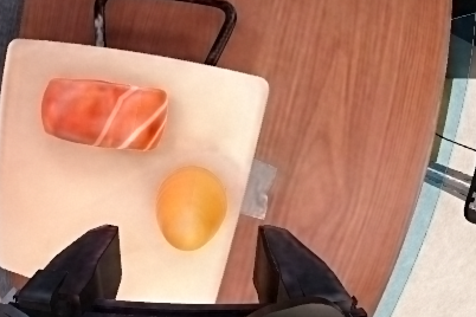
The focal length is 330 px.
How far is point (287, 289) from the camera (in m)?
0.078
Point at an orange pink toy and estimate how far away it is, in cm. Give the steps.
Location: (113, 118)
Opposite edges: (98, 147), (108, 81)
Span in pixels = √((108 − 98)² + (147 − 81)²) = 67 px
Real span ≈ 2.9 cm
Distance = focal length × real span / span in pixels = 330 × 2.9 / 67 = 14.3 cm
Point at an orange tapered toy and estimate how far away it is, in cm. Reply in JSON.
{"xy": [193, 195], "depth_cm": 13.7}
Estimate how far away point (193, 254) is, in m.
0.179
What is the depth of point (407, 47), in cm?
23.7
